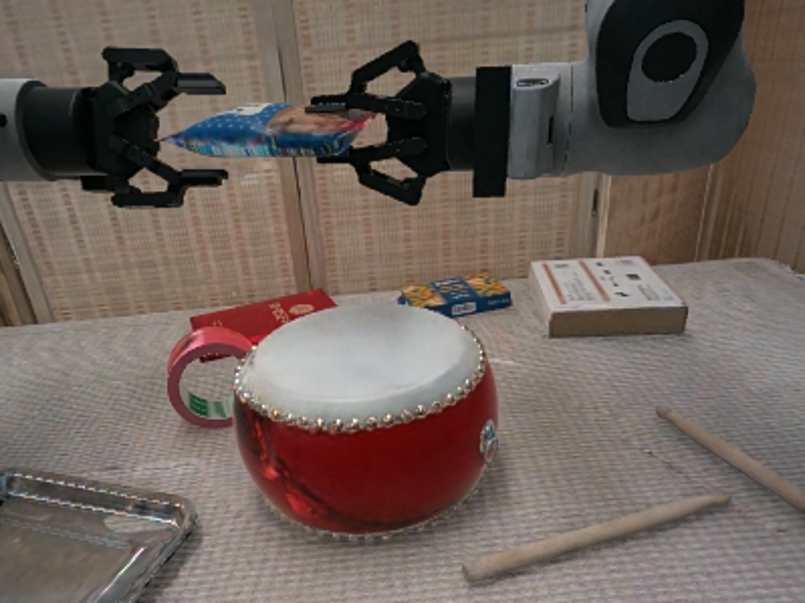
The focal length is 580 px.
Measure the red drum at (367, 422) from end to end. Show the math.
Actual span ≈ 21.9 cm
Opposite edges: (234, 422), (498, 422)
Span in the image = 498 − 234 = 264 px
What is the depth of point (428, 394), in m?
0.45
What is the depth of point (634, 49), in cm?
37.2
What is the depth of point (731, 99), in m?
0.42
